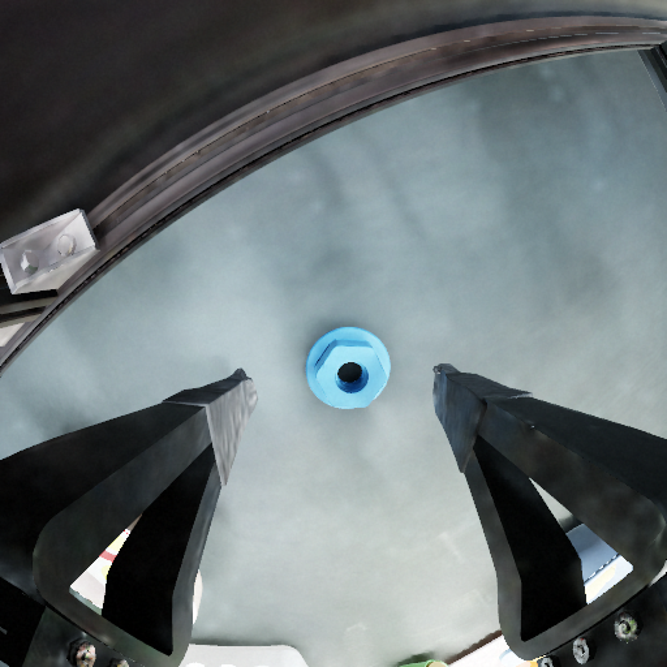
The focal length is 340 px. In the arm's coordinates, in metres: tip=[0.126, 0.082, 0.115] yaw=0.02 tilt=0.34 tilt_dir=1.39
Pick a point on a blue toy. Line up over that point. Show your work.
Blue toy: at (360, 343)
Spot straight below the gripper: (336, 355)
Gap right in the picture ≈ 0.009 m
Gap up in the picture ≈ 0.004 m
Picture right, in the arm's axes = (cos(yaw), sin(yaw)) = (cos(0.02), sin(0.02)) = (1.000, 0.020)
Picture up, in the arm's axes = (-sin(yaw), cos(yaw)) = (-0.020, 1.000)
Move = gap right × picture right + gap up × picture up = 0.009 × (1.000, 0.020) + 0.004 × (-0.020, 1.000) = (0.009, 0.004) m
New position = tip + move = (0.126, 0.082) + (0.009, 0.004) = (0.135, 0.086) m
Length of the move = √(0.009² + 0.004²) = 0.010 m
Lined up before moving (within 0.02 m)? 0.010 < 0.02, so yes
